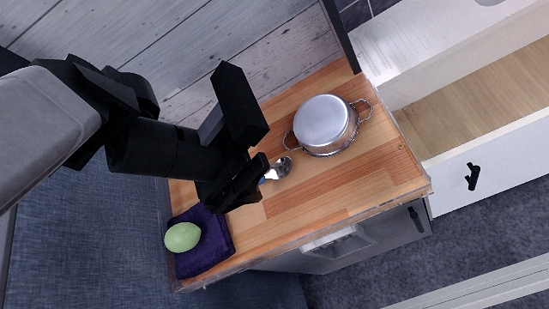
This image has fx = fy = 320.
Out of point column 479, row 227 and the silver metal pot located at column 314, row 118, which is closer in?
The silver metal pot located at column 314, row 118
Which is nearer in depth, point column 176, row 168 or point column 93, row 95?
Point column 93, row 95
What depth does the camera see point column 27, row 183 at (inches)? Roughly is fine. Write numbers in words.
Six inches
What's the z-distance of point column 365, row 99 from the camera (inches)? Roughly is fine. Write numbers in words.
Eighteen inches
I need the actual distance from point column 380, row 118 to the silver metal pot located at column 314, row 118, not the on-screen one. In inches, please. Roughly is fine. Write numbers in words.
Four inches
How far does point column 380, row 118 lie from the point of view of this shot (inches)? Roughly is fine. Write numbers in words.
Eighteen inches
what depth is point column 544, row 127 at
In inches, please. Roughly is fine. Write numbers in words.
Twenty inches
